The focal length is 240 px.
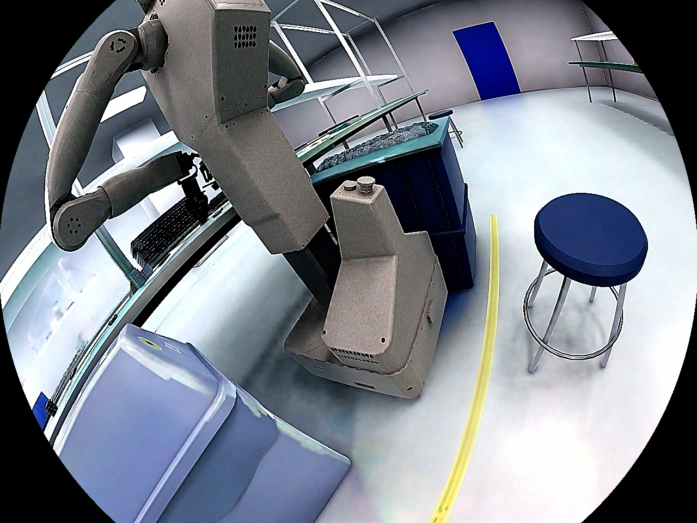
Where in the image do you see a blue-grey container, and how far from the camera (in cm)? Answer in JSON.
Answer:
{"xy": [202, 461], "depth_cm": 24.1}

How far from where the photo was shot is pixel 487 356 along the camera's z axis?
0.685 m

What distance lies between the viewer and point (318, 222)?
2.268 ft

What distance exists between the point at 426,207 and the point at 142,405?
893 mm

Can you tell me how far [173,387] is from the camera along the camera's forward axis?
247mm

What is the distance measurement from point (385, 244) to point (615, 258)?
0.514 m

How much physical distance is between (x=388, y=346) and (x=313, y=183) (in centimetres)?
63.8

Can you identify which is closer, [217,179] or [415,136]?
[217,179]

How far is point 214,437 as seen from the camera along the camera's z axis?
269mm

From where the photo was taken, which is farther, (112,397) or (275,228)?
(275,228)

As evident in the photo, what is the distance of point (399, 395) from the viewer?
66.9cm

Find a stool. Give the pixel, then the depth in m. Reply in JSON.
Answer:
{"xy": [603, 229], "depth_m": 0.305}

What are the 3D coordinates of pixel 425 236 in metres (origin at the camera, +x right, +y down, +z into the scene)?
(0.247, -0.080, 0.749)

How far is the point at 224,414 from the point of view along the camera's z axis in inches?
11.10

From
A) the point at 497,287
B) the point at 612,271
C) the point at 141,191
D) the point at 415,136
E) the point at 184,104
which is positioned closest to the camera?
the point at 612,271

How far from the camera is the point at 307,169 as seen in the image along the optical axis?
51.83 inches

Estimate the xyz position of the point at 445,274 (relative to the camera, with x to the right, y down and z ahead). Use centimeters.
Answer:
(40.5, 5.6, 95.4)

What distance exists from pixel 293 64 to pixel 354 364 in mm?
1137

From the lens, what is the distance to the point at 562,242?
356mm
